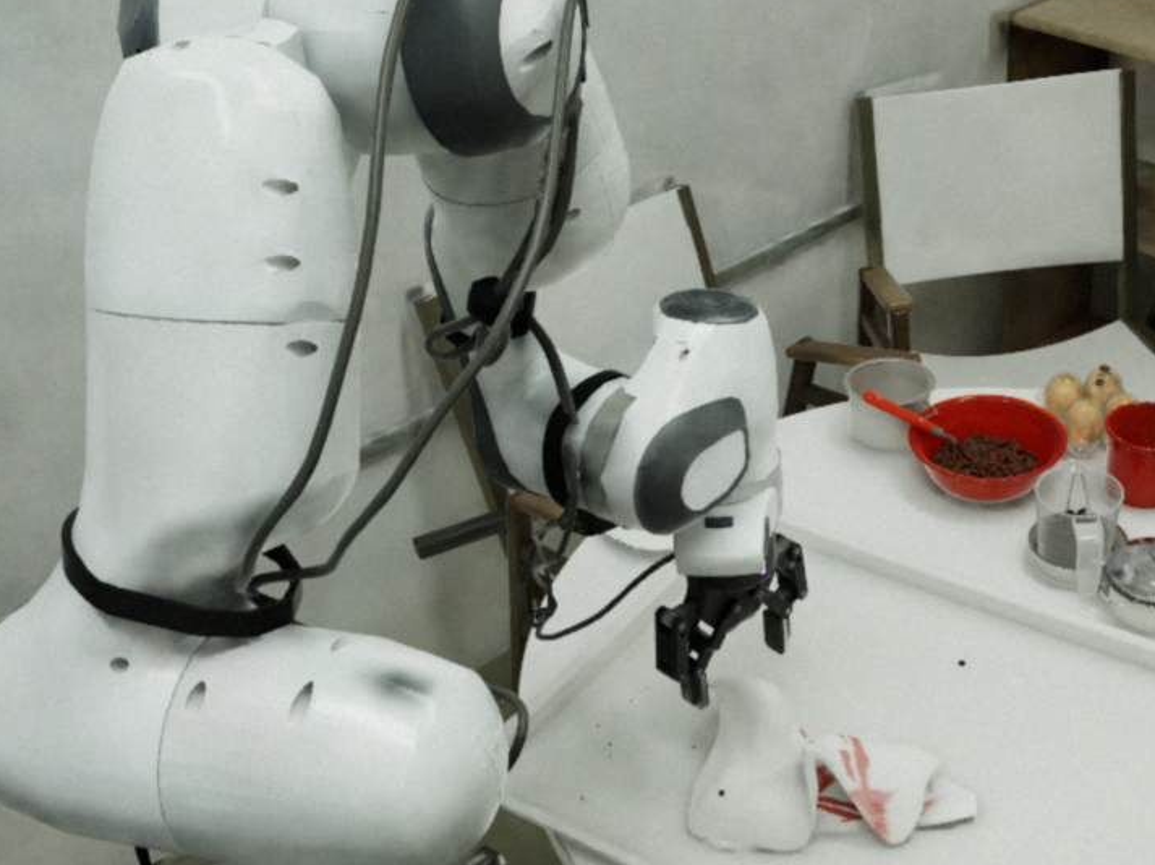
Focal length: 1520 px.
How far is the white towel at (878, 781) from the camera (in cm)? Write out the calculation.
True size ≈ 22.3 cm
Edge pixels: (706, 758), (975, 795)
Size in pixels = √((975 - 706)² + (795 - 758)²) = 272 px
Depth = focal length × true size / size in pixels = 1520 × 22.3 / 272 = 124.6 cm
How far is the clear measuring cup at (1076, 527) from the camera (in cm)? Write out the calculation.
True size ≈ 7.5 cm
Edge pixels: (1037, 518), (1114, 537)
Size in pixels = √((1114 - 1037)² + (537 - 518)²) = 79 px
Depth = focal length × true size / size in pixels = 1520 × 7.5 / 79 = 144.3 cm
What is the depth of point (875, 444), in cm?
165.6
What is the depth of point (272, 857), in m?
0.645
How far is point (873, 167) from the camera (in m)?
2.425
